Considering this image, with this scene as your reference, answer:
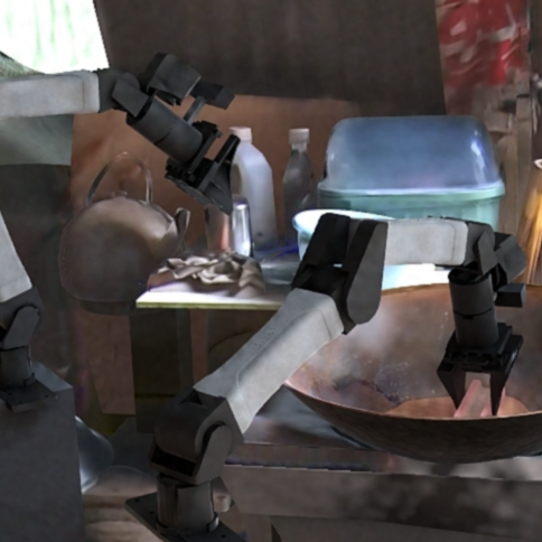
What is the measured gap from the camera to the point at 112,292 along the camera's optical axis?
2701 mm

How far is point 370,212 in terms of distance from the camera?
2.549 m

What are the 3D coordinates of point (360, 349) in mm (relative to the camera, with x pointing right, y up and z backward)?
(129, -115, -2086)

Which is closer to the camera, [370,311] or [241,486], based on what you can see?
[370,311]

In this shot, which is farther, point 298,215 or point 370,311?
point 298,215

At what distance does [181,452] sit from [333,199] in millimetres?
1046

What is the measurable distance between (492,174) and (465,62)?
25.8cm

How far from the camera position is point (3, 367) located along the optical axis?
2054 millimetres

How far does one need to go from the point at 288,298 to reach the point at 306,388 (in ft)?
0.890

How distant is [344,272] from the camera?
67.21 inches

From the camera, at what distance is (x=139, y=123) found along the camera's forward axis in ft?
6.823

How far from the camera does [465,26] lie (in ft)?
8.596

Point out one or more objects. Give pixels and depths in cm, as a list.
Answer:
- metal kettle (85,260): 269.6 cm
- crumpled rag (181,272): 251.3 cm
- storage box lid (440,167): 253.1 cm

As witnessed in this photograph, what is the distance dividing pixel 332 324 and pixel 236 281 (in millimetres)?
763

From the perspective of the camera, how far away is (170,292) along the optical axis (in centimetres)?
249.4

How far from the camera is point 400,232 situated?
1.767 meters

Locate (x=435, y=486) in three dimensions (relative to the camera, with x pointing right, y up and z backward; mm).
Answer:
(206, -271, -1803)

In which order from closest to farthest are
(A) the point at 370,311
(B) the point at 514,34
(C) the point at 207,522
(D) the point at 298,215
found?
(C) the point at 207,522, (A) the point at 370,311, (D) the point at 298,215, (B) the point at 514,34
